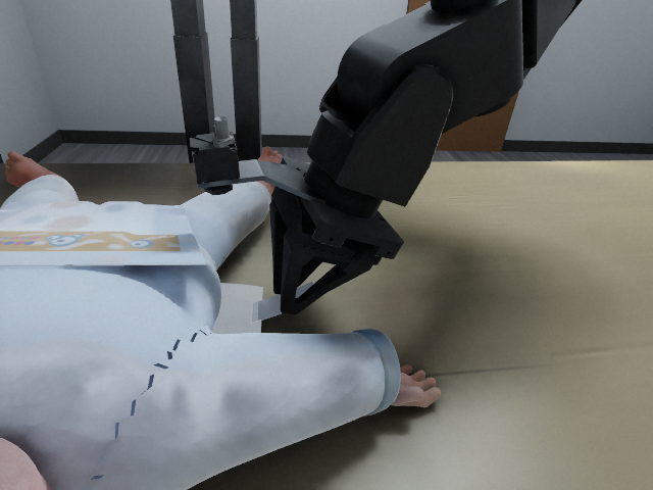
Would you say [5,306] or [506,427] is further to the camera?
[506,427]

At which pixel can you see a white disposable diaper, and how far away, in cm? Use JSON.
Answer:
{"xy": [108, 231], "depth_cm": 25.5}

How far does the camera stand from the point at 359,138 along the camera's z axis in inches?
9.04

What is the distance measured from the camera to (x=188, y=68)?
2.342 ft

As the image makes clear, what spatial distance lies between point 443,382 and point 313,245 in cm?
13.6

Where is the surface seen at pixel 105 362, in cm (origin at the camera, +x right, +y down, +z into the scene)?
(-9.2, 4.9, 17.0)

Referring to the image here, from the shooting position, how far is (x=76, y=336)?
17.3 centimetres

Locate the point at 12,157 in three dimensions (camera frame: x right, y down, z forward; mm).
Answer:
(-339, -94, 440)

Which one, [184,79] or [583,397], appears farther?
[184,79]

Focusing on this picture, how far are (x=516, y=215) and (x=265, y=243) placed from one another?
32.1cm

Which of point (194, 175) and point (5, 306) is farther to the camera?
point (194, 175)

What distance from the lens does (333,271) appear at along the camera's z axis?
1.010ft

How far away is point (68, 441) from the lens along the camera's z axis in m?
0.156

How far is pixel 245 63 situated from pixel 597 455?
71.8 centimetres

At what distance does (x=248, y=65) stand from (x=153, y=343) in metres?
0.645

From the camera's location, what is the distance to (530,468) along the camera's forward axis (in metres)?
0.242

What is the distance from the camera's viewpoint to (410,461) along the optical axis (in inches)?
9.47

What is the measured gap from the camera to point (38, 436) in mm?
152
